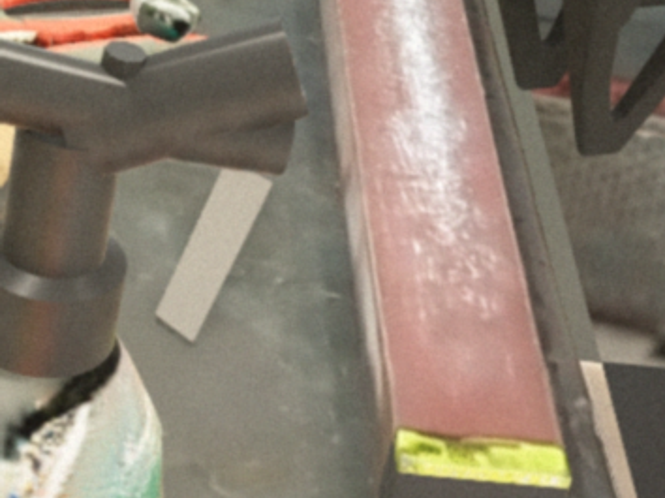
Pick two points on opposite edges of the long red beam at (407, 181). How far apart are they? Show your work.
True size: about 5.6 cm
Edges: (342, 190), (501, 170)
Size in pixels = sqrt((501 - 342)^2 + (190 - 170)^2) = 160 px
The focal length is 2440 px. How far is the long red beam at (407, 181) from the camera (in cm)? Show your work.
Distance from the camera = focal length * true size / size in pixels = 2440 * 5.6 / 160 = 85.4 cm
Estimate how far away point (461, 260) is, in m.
0.797
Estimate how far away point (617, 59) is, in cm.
202.3
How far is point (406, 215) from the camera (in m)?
0.812
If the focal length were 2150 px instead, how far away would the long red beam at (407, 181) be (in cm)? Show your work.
Distance from the camera = focal length * true size / size in pixels = 2150 * 5.6 / 160 = 75.2 cm
